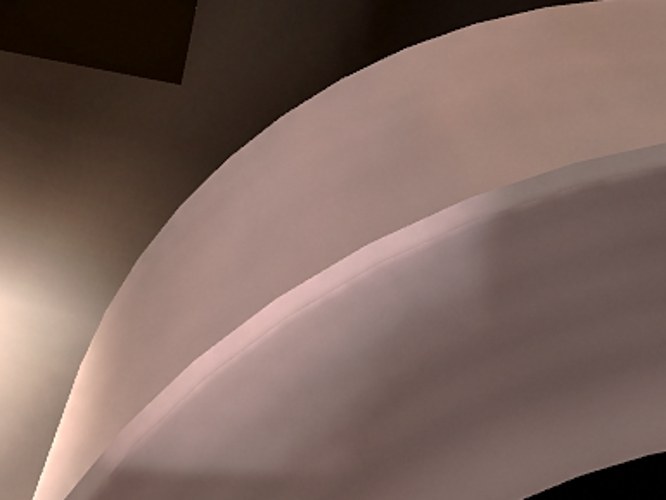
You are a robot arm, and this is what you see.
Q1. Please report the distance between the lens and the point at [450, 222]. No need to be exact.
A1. Close to 8 cm.

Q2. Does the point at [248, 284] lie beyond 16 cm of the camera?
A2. no

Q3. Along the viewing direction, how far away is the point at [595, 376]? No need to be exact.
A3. 9 cm, roughly.

